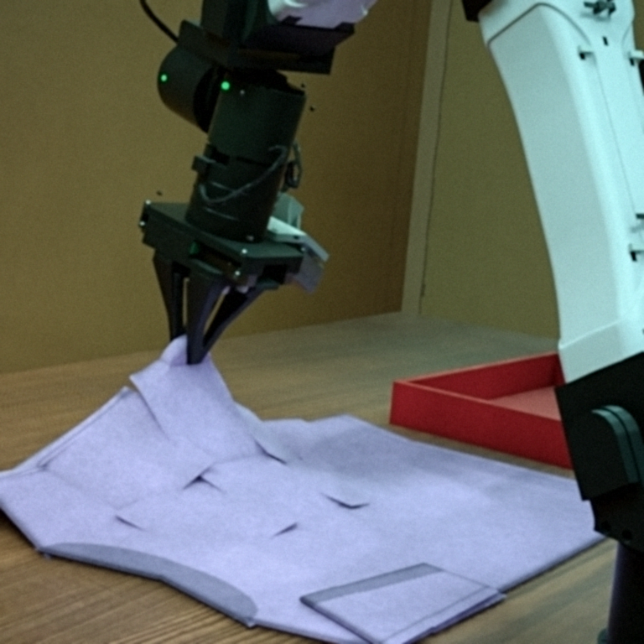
Estimate how far from the lens the spot at pixel x=641, y=97 is. [m] Answer: 0.70 meters
Which one is farther, camera-wise: the spot at pixel x=267, y=124 or the spot at pixel x=605, y=124? Answer: the spot at pixel x=267, y=124
Along the viewing direction, how far away is the spot at pixel x=438, y=14? [m] Answer: 1.90 meters
depth from camera for the spot at pixel x=452, y=423
[m] Answer: 1.25 meters
What is the distance between the camera and the spot at pixel x=132, y=318? [m] Answer: 1.50 meters
Find the depth of the spot at pixel x=138, y=367. [m] Answer: 1.44 meters
How far from the spot at pixel x=132, y=318 is the spot at pixel x=438, y=14? [m] Answer: 0.67 meters
